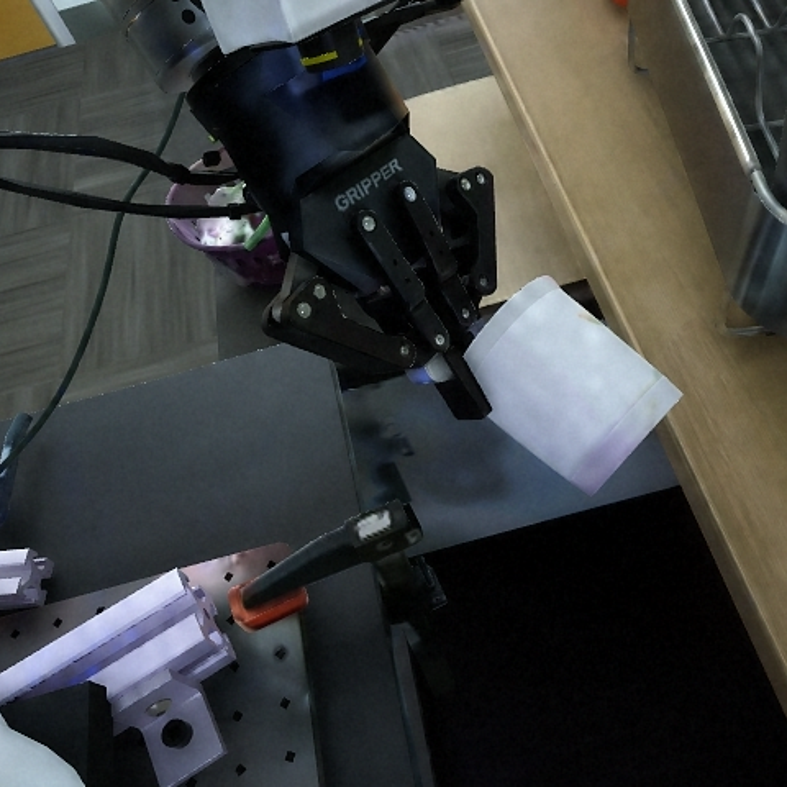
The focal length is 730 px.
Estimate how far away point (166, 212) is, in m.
0.303
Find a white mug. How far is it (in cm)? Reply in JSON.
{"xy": [607, 412], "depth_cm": 30.6}
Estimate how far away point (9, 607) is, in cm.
43.1
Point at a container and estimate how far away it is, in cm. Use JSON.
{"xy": [256, 246], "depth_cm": 69.5}
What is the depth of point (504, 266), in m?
0.744
